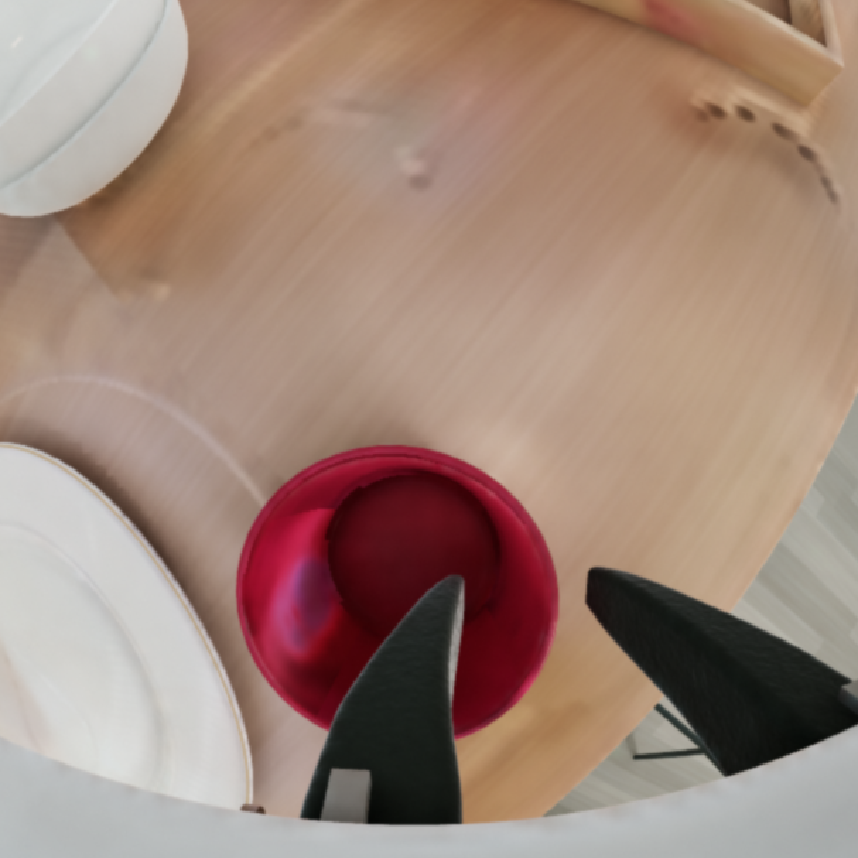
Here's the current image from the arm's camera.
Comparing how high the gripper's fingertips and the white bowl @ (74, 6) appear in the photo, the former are lower.
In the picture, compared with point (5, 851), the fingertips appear higher.
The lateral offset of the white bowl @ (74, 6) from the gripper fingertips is 24.5 cm left.
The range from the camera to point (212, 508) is 20.4 cm.
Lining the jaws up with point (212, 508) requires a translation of 12.4 cm left and 0.2 cm up.
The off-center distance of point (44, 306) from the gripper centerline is 24.0 cm left.
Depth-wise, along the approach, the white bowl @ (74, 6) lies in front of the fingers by 6.7 cm.
